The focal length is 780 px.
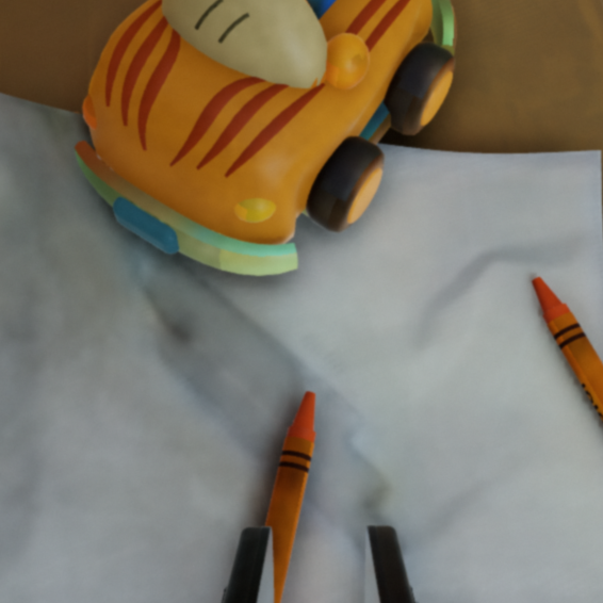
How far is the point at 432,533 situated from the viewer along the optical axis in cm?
20.2

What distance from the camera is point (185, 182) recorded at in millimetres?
204

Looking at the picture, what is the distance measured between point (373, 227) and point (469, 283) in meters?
0.033

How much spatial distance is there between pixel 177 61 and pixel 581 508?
0.518 feet

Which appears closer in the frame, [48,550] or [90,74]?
[48,550]

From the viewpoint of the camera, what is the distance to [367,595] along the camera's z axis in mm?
169

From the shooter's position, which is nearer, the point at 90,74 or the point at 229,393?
the point at 229,393

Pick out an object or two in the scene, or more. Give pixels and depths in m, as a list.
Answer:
- orange crayon (601, 398): 0.211 m
- orange toy car (194, 110): 0.198 m

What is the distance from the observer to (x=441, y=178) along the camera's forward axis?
241mm

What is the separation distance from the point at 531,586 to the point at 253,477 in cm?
7.6

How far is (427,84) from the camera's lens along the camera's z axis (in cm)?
23.0

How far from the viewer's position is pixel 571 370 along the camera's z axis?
220mm

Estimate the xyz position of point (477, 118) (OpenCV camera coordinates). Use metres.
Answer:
(0.059, -0.061, 0.258)

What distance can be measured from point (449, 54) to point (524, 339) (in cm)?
8.9

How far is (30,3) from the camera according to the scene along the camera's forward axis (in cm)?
27.4

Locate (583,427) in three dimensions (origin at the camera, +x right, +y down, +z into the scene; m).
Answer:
(0.077, 0.035, 0.214)

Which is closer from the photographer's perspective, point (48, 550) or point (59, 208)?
point (48, 550)

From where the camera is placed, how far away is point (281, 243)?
0.724 feet
